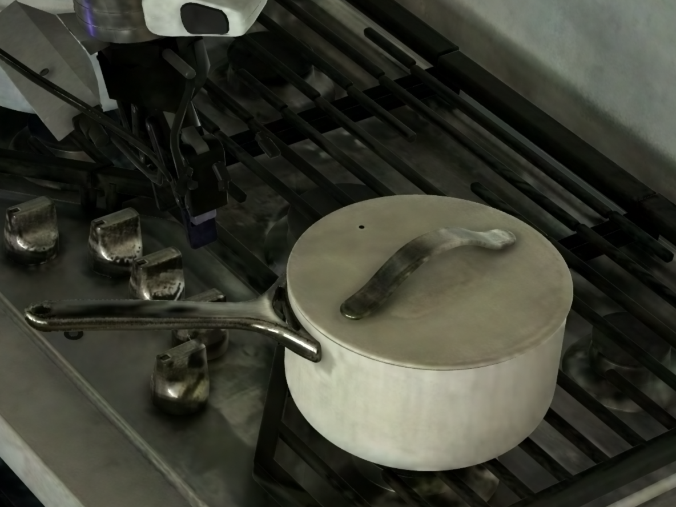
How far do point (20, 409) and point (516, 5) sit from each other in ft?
2.08

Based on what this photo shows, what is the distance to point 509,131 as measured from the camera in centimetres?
215.4

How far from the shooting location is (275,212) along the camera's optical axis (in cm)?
206.8

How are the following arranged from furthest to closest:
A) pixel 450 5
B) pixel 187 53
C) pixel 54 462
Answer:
pixel 450 5
pixel 54 462
pixel 187 53

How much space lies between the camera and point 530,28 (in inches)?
85.35

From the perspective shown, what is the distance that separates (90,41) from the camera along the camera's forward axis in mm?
1577

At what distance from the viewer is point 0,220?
2.00m

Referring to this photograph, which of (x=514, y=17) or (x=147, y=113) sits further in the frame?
(x=514, y=17)

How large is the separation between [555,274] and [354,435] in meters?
0.18

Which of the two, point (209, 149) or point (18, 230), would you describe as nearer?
point (209, 149)

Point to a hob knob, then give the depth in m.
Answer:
(185, 370), 1.802 m

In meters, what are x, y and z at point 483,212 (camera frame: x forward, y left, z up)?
(1.777, -0.107, 0.030)

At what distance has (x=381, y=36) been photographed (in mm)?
2197

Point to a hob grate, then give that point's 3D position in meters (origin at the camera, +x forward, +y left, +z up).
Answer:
[50, 171], at (2.002, 0.238, 0.068)

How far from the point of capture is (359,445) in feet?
5.54

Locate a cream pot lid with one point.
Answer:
(455,282)

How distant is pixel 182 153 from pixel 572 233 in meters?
0.55

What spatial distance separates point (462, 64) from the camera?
7.111 ft

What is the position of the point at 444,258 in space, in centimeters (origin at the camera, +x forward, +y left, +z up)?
(172.6, -7.6, -0.4)

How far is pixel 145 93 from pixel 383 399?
26.5cm
